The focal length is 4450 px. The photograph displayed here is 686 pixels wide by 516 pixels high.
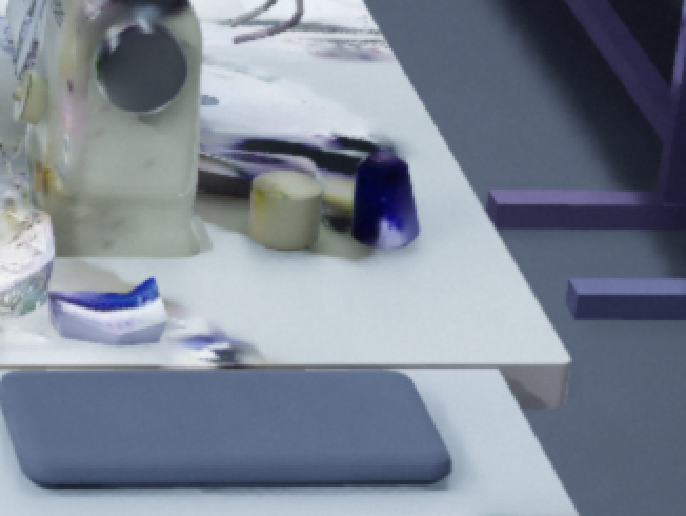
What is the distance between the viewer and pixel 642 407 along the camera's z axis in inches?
207.85

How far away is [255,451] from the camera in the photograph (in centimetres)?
334.2

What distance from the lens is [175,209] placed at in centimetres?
369.0

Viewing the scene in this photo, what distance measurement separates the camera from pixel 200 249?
3724 millimetres

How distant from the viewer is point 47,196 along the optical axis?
144.22 inches

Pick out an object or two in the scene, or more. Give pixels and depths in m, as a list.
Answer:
- dark grey knob (131, 72): 3.571 m
- beige cylinder (272, 209): 3.723 m
- dark purple tapered cylinder (381, 184): 3.742 m
- blue-white pack (106, 312): 3.550 m
- dark blue-grey slab (112, 441): 3.333 m

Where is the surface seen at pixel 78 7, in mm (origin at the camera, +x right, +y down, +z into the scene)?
(-213, -202, 3598)

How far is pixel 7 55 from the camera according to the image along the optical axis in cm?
407.4

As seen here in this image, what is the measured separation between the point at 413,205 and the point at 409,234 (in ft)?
0.083

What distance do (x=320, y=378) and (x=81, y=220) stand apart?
1.024 ft

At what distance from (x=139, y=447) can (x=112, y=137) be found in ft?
1.261

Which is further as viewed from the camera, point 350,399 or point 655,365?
point 655,365

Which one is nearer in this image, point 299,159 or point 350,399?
point 350,399

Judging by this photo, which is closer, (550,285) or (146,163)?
(146,163)

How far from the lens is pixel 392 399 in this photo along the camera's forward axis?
3448 mm

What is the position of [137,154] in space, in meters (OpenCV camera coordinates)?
(-0.167, -0.084, 3.639)

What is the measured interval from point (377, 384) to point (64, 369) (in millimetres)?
244

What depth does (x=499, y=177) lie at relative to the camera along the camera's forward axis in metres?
5.872
